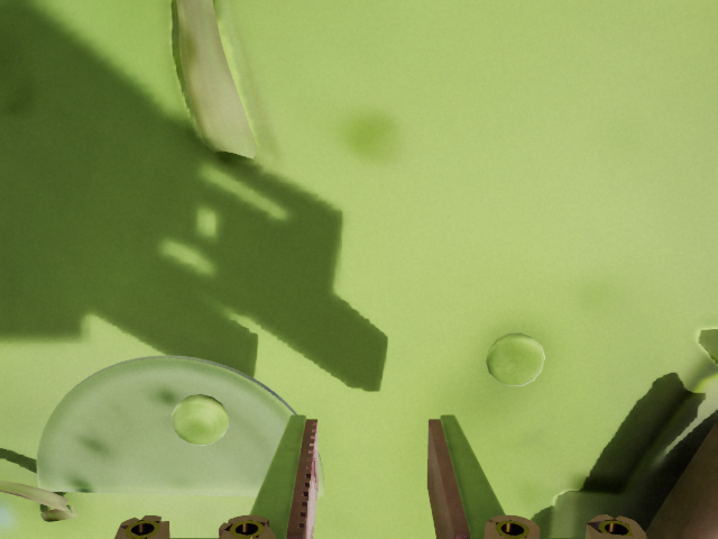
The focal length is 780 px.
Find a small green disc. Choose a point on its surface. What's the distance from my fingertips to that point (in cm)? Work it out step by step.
Where the fingertips would meet: at (372, 454), depth ≈ 20.3 cm
Small green disc: at (514, 366), depth ≈ 21.8 cm
Forward = object depth − fingertip depth = 21.8 − 20.3 = 1.5 cm
Right of the fingertips ≈ 4.0 cm
Down from the fingertips ≈ -2.1 cm
Total distance = √(forward² + right² + down²) = √(1.5² + 4.0² + (-2.1)²) = 4.8 cm
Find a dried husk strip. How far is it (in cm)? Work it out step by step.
Location: (209, 67)
Edges: (186, 88), (230, 74)
Size in the image = √((230 − 186)² + (88 − 74)²) = 46 px
Actual size ≈ 1.1 cm
Distance from the camera = focal length × actual size ÷ size in the image = 780 × 1.1 ÷ 46 = 18.7 cm
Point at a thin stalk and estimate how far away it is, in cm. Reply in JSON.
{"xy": [5, 485], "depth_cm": 22.9}
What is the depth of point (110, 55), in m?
0.19
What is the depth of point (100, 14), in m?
0.19
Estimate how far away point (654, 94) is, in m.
0.20
